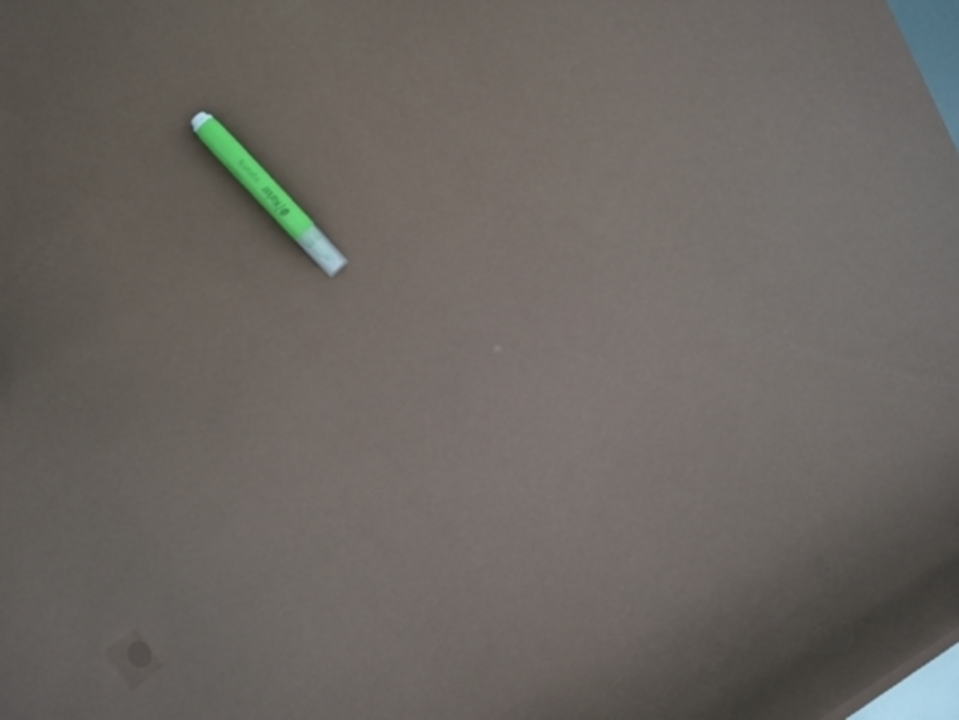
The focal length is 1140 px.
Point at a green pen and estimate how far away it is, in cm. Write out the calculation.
Position in the image: (243, 174)
Edge pixels: (195, 115), (303, 231)
Size in pixels = sqrt((303 - 195)^2 + (231 - 115)^2) = 158 px
Actual size: about 10.1 cm
Depth = focal length * actual size / size in pixels = 1140 * 10.1 / 158 = 72.9 cm
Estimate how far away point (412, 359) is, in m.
0.766
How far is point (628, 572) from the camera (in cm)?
78.6
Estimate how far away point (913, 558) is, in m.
0.833
